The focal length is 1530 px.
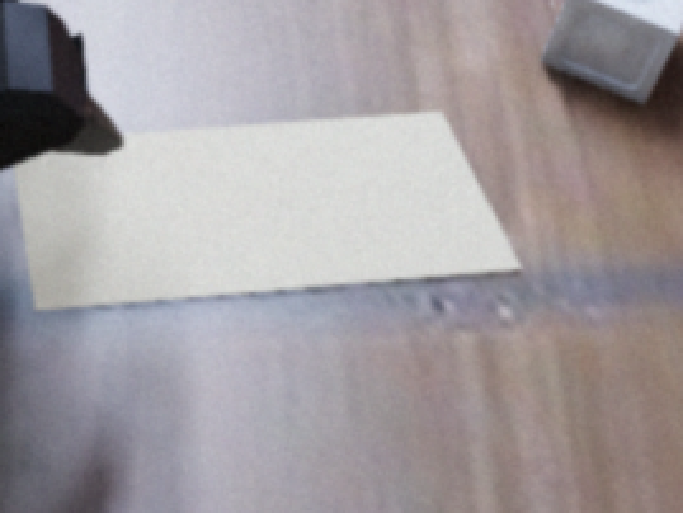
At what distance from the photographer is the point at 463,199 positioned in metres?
0.668

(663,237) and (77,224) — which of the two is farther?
(663,237)

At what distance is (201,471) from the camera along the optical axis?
58.9 cm

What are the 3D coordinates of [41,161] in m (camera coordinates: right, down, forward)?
(-0.126, -0.040, 0.648)

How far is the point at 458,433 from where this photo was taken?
24.11 inches

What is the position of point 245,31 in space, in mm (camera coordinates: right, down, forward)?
(-44, -103, 701)

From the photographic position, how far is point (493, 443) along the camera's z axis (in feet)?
2.009

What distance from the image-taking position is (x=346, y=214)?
2.151 ft

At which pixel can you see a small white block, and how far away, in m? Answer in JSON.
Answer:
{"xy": [597, 34], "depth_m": 0.686}

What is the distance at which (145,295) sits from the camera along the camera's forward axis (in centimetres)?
62.2

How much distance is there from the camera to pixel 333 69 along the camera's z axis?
2.285 feet

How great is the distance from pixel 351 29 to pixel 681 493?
0.851 feet

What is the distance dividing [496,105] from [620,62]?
0.198 feet

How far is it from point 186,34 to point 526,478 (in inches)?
9.97

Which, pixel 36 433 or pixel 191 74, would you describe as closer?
pixel 36 433

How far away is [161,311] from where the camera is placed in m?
0.622

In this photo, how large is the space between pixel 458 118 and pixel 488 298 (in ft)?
0.306

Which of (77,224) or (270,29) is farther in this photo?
(270,29)
